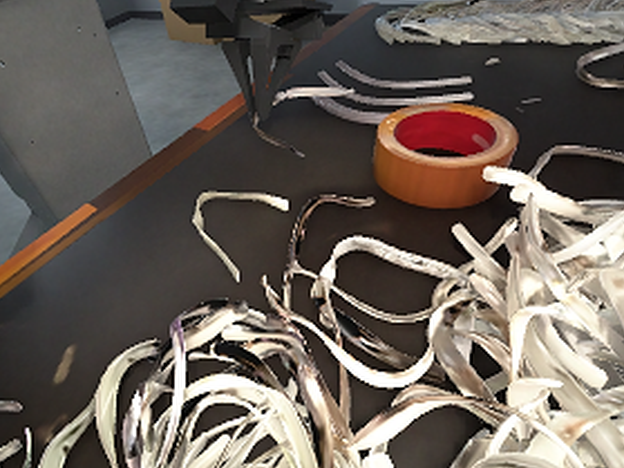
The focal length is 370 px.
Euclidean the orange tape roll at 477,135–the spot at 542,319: 22.1 centimeters
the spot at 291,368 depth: 20.8 centimeters
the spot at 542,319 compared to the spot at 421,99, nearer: the spot at 542,319
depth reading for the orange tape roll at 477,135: 36.8 centimeters
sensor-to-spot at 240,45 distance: 31.7 centimeters
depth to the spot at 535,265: 20.4 centimeters
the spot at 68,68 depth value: 37.9 centimeters
